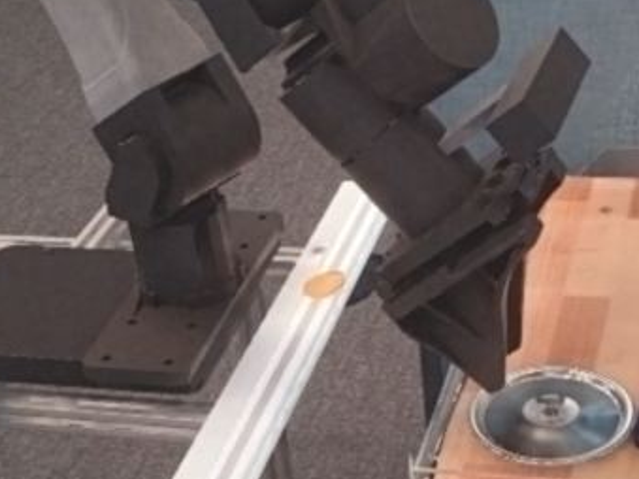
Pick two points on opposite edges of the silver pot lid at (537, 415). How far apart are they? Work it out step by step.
Actual span: about 9.5 cm
Opposite edges: (467, 415), (634, 415)
Apparent span = 634 - 467 = 167 px
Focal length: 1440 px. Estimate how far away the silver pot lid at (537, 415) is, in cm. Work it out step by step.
Distance = focal length * actual span / apparent span = 1440 * 9.5 / 167 = 81.9 cm
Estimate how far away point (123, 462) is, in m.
1.71
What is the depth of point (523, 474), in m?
0.79
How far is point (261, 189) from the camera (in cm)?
229.0
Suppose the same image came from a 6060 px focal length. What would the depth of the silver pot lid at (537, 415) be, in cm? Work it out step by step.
Distance = focal length * actual span / apparent span = 6060 * 9.5 / 167 = 344.7 cm
